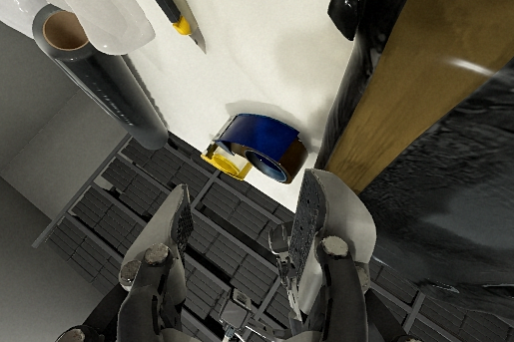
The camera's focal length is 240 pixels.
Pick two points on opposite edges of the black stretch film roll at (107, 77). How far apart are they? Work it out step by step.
Real size ~ 46.9 cm
Opposite edges: (38, 13), (168, 135)
Size in the image = sqrt((168 - 38)**2 + (135 - 13)**2) = 178 px
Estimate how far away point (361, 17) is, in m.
0.120
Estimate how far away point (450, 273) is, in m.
0.281
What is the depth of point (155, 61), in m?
0.422
